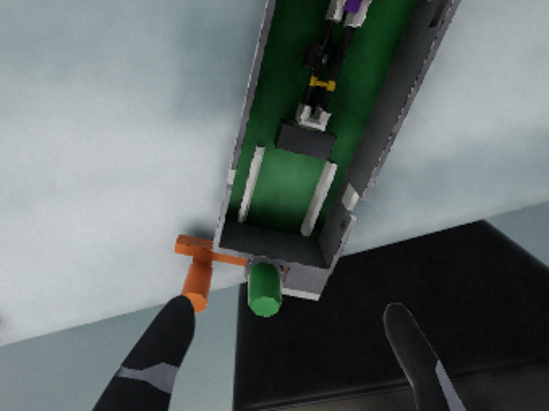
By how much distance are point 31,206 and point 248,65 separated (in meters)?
0.16

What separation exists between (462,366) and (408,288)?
99 millimetres

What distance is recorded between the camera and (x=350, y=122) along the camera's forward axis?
161 millimetres

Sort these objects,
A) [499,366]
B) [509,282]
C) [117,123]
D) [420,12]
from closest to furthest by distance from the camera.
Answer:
[420,12], [117,123], [499,366], [509,282]

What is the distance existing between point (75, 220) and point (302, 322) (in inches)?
11.02

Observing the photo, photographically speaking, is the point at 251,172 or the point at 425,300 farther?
the point at 425,300

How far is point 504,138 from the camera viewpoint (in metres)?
0.17

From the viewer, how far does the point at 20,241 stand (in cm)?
18.3

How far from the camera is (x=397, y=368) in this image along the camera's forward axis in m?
0.30

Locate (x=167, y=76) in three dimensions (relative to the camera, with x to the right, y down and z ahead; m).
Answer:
(-0.055, -0.065, 0.145)

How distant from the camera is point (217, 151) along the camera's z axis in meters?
0.17

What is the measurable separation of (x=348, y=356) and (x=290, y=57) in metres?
0.30

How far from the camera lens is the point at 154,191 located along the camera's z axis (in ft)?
0.57

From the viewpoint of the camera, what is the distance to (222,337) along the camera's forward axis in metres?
1.48

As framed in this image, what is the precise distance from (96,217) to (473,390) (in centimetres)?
35.8

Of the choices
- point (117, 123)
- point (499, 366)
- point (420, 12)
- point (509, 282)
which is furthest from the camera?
point (509, 282)

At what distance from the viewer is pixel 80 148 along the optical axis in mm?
158

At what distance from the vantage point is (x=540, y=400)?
0.31 m

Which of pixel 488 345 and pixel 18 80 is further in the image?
pixel 488 345

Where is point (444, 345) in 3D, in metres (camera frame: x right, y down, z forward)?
(0.164, 0.137, 0.310)

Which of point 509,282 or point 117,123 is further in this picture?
point 509,282

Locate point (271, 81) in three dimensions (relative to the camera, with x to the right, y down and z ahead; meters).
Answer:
(-0.003, -0.062, 0.148)

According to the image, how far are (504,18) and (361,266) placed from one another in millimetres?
329
